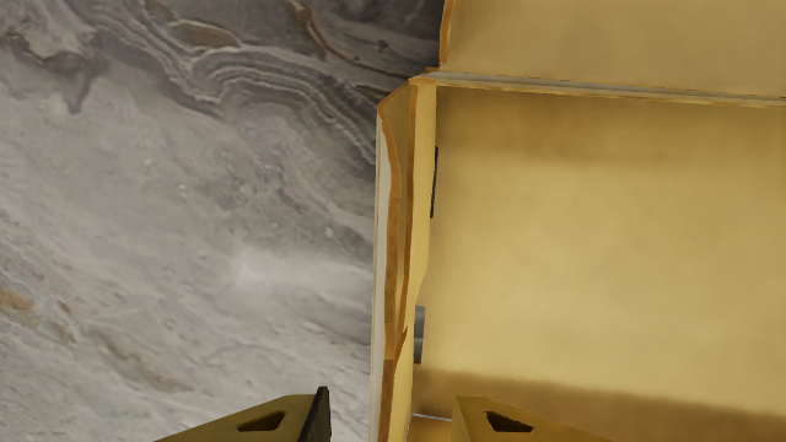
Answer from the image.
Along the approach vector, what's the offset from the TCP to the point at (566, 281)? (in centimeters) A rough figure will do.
5 centimeters
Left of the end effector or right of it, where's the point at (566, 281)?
right
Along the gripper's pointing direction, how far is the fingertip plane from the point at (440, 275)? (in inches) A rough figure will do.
2 inches
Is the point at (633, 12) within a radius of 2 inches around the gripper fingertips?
no
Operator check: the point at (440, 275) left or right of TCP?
right
